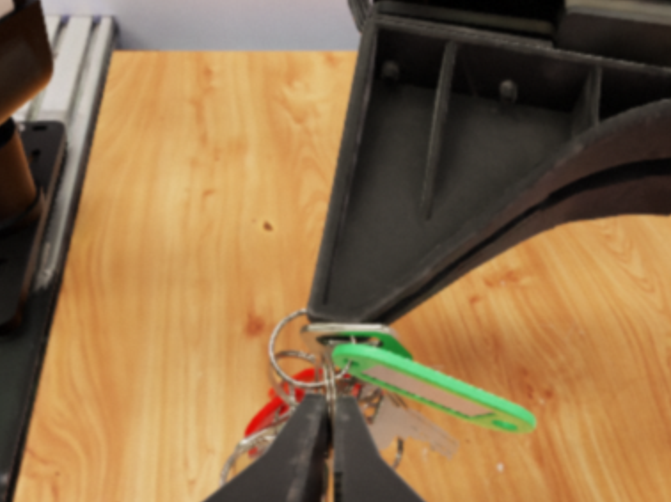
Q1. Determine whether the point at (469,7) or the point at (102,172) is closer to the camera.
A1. the point at (469,7)

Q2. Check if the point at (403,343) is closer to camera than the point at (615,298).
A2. yes

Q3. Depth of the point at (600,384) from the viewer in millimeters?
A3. 393 mm

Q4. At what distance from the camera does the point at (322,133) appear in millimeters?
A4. 562 mm

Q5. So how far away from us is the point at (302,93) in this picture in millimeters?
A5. 606 mm

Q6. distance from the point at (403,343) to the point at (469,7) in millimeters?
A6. 102 mm

